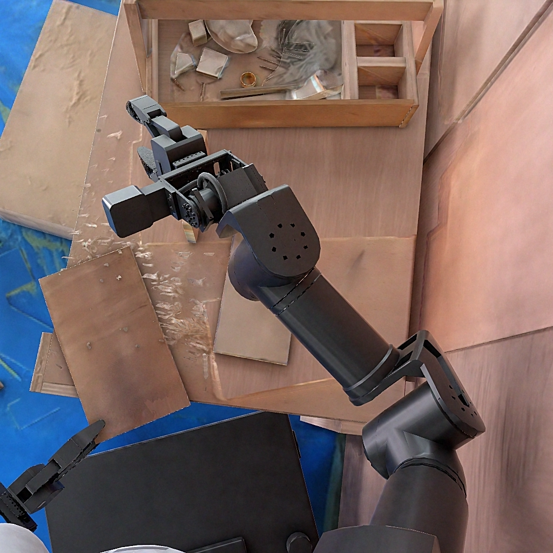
The spot at pixel (1, 302) lies at a distance from the small block located at (197, 29) of about 1028 millimeters.
Relative to the camera, the small block located at (197, 29) sits at a depth of 1116 millimeters.
The camera is separated from the spot at pixel (194, 0) by 938 millimeters.
Of the spot at pixel (344, 50) and the spot at pixel (29, 378), the camera is farther from the spot at pixel (29, 378).
The range from the camera to the flat square block located at (210, 63) is 1123 millimeters.
Measured in 3D, the distance from the flat square block located at (210, 63) to the spot at pixel (194, 0) is 188 millimeters.
Between the spot at pixel (1, 302) and the spot at pixel (434, 62), the object deeper in the scene is the spot at pixel (1, 302).
Of the spot at pixel (494, 440) and the spot at pixel (71, 216), the one sitting further away is the spot at pixel (71, 216).
